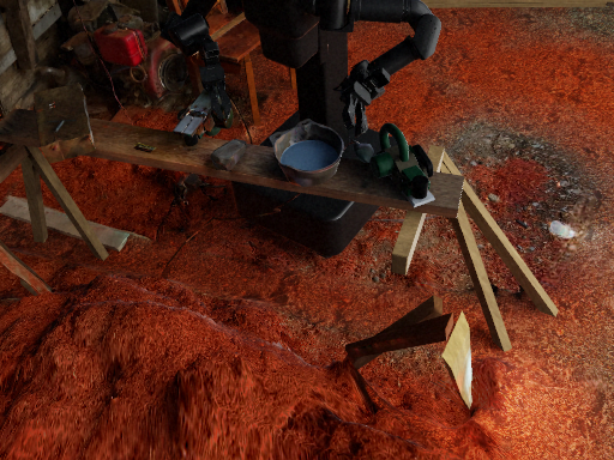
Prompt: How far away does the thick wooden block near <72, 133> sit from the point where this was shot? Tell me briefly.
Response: 7.5 ft, roughly.

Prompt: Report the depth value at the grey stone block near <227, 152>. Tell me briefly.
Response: Its depth is about 7.3 ft.

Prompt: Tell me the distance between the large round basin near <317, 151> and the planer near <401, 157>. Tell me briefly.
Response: I get 1.0 ft.

